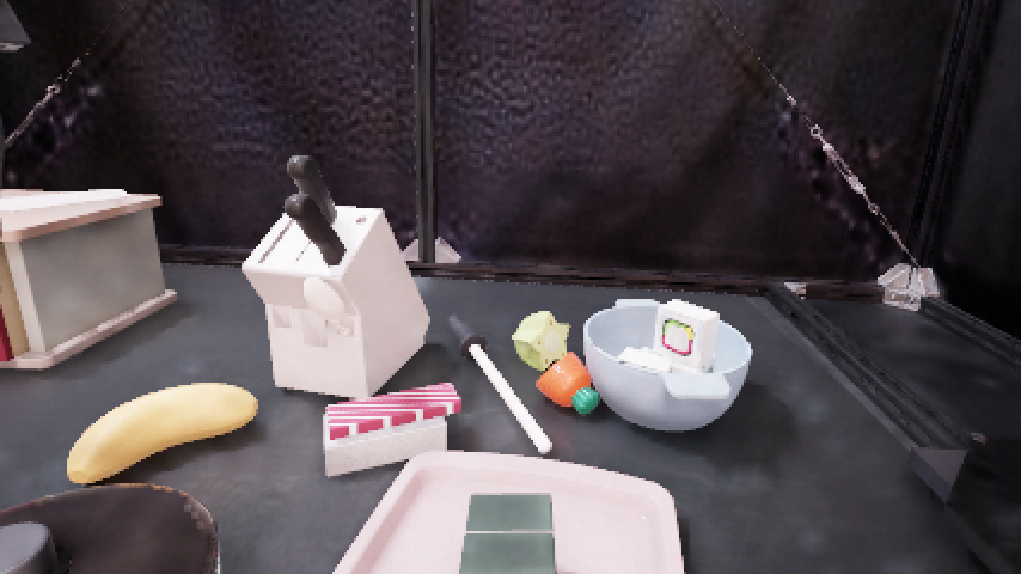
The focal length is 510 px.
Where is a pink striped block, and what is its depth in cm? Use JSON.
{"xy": [417, 429], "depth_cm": 30.8}
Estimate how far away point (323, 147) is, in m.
0.62
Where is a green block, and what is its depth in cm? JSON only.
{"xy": [486, 510], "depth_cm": 22.1}
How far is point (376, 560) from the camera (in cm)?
23.5
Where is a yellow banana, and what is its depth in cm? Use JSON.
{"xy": [118, 436], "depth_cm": 27.8}
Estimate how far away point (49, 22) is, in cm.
59.7
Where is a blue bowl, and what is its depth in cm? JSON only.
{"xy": [694, 407], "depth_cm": 32.7}
